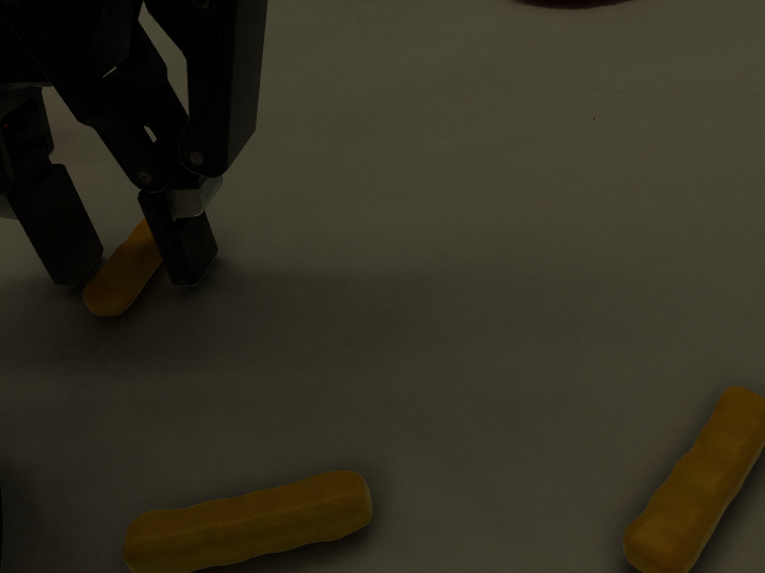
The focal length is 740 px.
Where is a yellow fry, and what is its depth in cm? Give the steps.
Location: (127, 267)
Edge pixels: (110, 257), (144, 285)
Size in pixels = √((144 − 110)² + (285 − 257)²) = 44 px
Physical size ≈ 1.4 cm
Distance from the camera = focal length × physical size / size in pixels = 740 × 1.4 / 44 = 23.5 cm
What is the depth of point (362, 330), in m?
0.225
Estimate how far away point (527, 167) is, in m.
0.293
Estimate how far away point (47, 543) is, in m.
0.175
